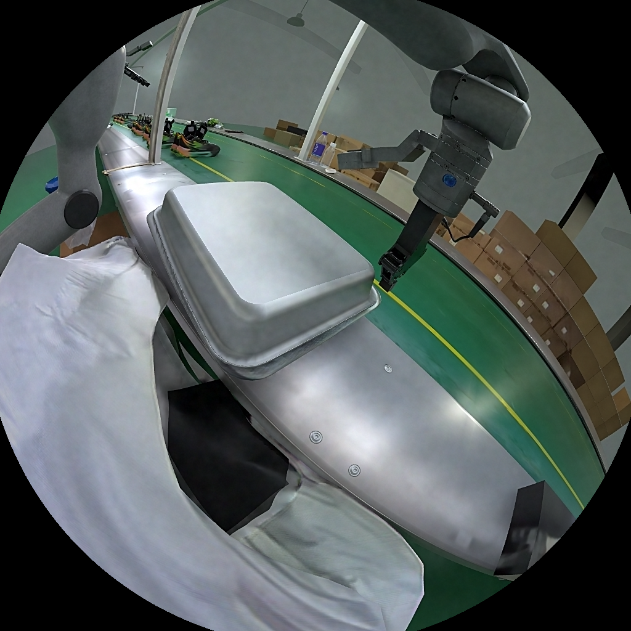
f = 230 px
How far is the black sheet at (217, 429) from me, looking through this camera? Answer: Around 221 millimeters
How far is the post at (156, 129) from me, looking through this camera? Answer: Around 477 millimeters
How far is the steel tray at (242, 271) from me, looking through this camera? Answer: Around 211 millimeters
